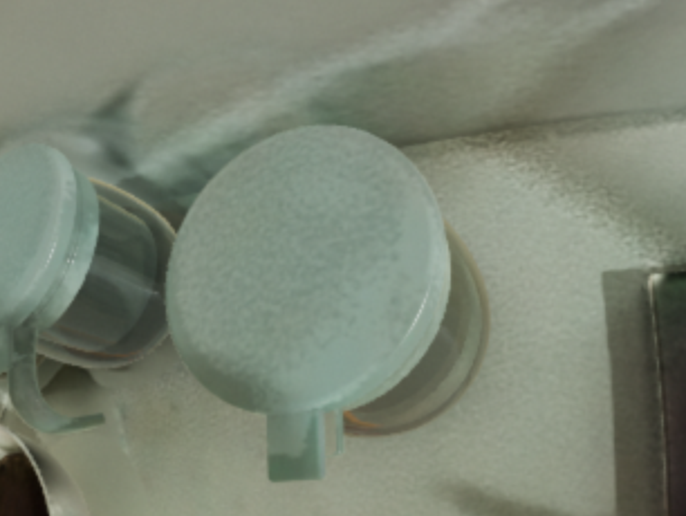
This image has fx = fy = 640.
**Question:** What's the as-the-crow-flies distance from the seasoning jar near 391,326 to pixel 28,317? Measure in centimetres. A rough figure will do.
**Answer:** 16cm or so.

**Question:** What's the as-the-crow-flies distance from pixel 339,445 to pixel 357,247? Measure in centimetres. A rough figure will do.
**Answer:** 5cm or so.

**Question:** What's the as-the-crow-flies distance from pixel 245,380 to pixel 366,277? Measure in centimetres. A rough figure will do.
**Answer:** 4cm or so.

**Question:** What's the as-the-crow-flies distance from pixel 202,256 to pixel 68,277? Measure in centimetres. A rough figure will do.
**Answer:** 8cm or so.

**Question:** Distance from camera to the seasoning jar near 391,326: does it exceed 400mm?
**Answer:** No

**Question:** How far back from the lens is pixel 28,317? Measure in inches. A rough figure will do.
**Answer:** I'd say 9in.

